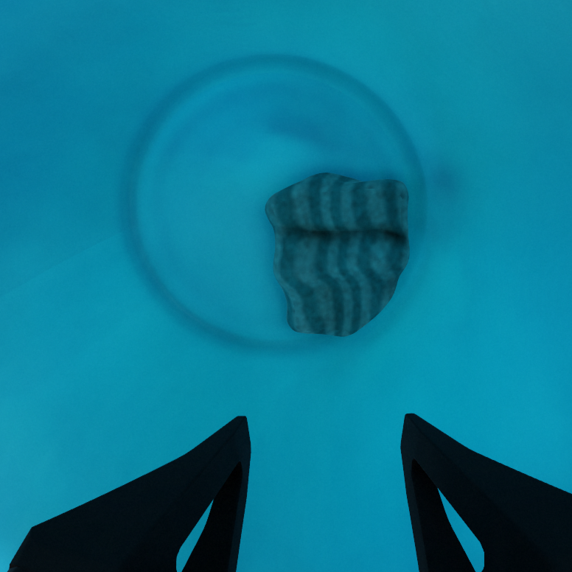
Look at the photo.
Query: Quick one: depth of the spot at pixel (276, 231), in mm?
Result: Around 259 mm.
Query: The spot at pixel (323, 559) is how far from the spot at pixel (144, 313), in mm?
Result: About 220 mm.
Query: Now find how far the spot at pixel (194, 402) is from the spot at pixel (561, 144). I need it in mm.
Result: roughly 255 mm
